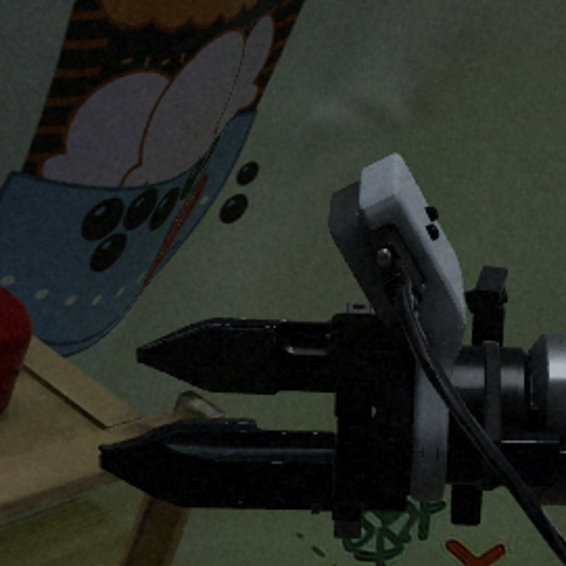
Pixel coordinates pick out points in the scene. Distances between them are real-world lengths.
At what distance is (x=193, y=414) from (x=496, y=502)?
396mm

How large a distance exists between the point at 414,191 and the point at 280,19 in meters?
0.462

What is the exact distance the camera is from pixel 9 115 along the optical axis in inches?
33.36

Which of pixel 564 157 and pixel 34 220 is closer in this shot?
pixel 34 220

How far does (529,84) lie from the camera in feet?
3.292

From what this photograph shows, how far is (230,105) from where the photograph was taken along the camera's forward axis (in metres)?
1.022

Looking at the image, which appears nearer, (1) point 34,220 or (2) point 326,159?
(1) point 34,220

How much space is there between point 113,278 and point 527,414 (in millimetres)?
417

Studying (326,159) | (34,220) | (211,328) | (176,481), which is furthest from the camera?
(326,159)

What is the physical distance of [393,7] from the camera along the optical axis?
104.2 cm

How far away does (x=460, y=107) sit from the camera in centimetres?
103.0

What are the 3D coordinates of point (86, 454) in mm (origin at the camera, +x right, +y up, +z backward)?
(-72, -63, -651)

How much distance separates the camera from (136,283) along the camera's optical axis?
1.015m

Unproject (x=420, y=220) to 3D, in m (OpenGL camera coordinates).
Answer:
(0.045, 0.021, -0.584)

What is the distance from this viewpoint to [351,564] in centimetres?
110.1

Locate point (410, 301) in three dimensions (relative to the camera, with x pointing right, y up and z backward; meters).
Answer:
(0.039, -0.006, -0.541)

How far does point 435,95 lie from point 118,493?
1.232 ft

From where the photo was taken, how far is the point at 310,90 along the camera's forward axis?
42.37 inches

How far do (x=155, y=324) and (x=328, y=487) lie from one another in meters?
0.581

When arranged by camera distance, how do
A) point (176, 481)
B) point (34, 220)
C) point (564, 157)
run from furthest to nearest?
1. point (564, 157)
2. point (34, 220)
3. point (176, 481)

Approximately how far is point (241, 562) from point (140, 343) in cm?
16.0

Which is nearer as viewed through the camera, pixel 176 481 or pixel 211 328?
pixel 176 481

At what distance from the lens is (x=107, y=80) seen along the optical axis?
0.866 metres
